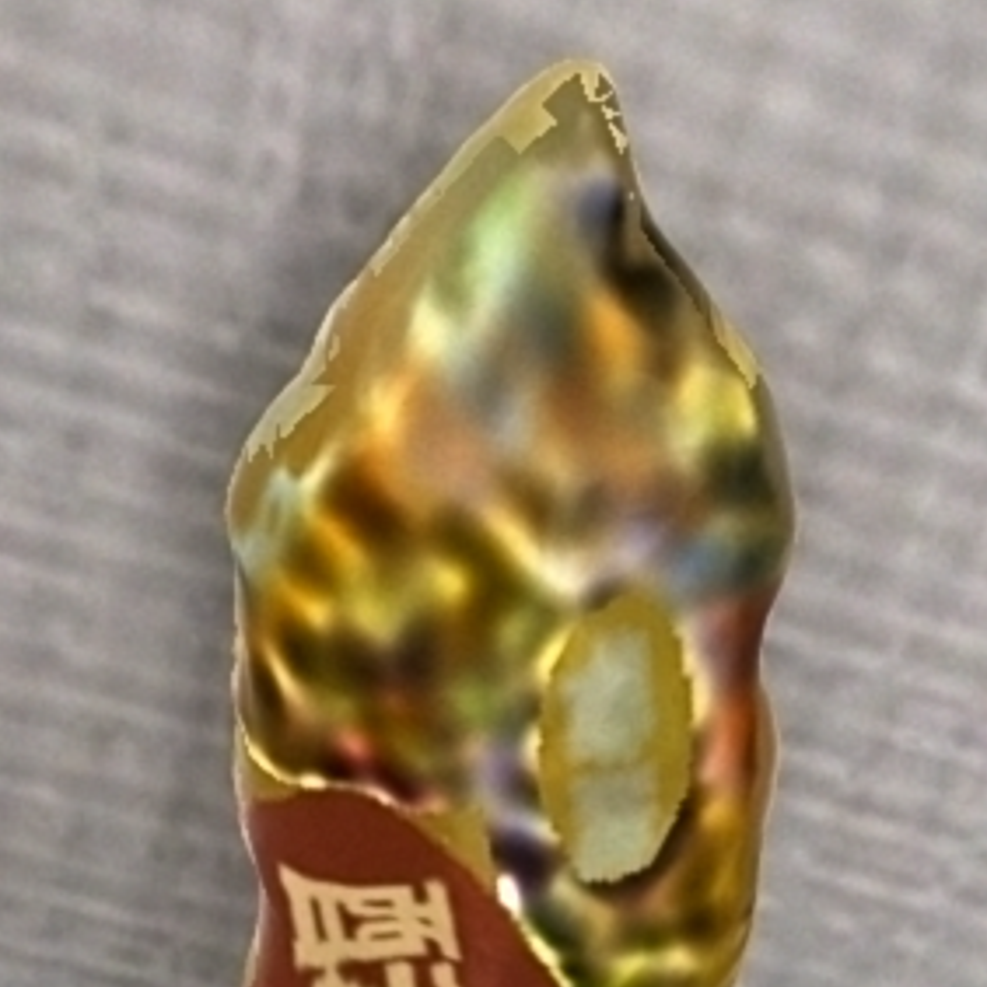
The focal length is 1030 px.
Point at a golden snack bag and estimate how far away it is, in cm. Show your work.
Location: (428, 670)
Edge pixels: (235, 743), (780, 743)
Apparent size = 780 - 235 = 545 px
Real size ~ 4.5 cm
Distance = focal length * real size / apparent size = 1030 * 4.5 / 545 = 8.5 cm
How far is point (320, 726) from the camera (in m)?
0.081
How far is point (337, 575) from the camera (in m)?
0.078
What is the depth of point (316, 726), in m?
0.081
